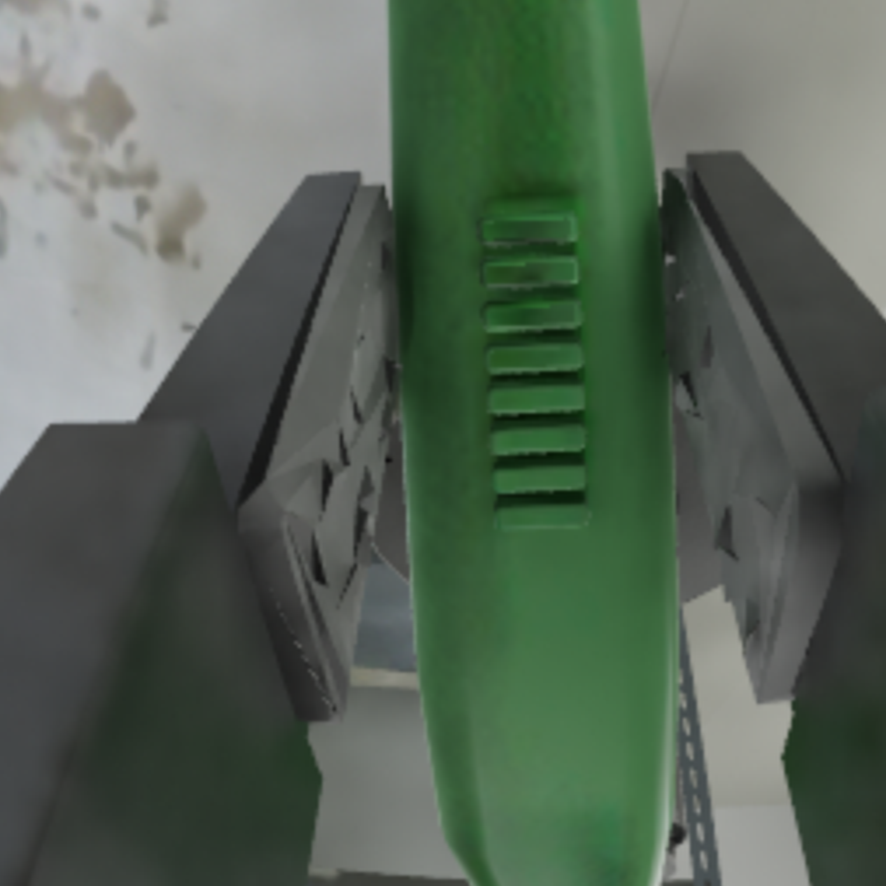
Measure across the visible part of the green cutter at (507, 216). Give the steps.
True span ≈ 1.9 cm
Opposite edges: (392, 222), (658, 210)
Apparent span = √((658 - 392)² + (222 - 210)²) = 266 px
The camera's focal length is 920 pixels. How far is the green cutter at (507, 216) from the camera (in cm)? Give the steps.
Depth = focal length × true span / apparent span = 920 × 1.9 / 266 = 6.6 cm
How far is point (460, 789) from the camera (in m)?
0.073
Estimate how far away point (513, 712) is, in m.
0.071
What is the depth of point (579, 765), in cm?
7.2
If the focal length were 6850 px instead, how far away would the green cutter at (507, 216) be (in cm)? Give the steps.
Depth = focal length × true span / apparent span = 6850 × 1.9 / 266 = 48.9 cm
